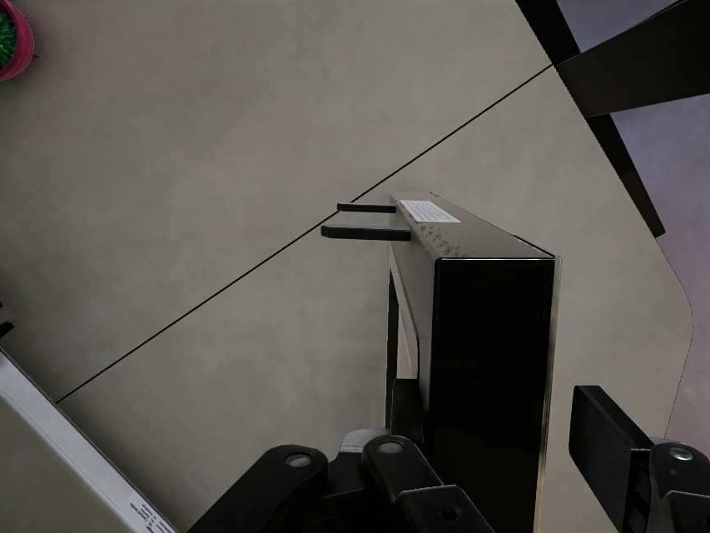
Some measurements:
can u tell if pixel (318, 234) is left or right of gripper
left
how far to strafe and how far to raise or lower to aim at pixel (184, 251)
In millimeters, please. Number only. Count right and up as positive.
-184, 0
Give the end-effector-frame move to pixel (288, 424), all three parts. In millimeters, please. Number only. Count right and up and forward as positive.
-111, -139, 267
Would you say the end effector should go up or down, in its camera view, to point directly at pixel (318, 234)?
up
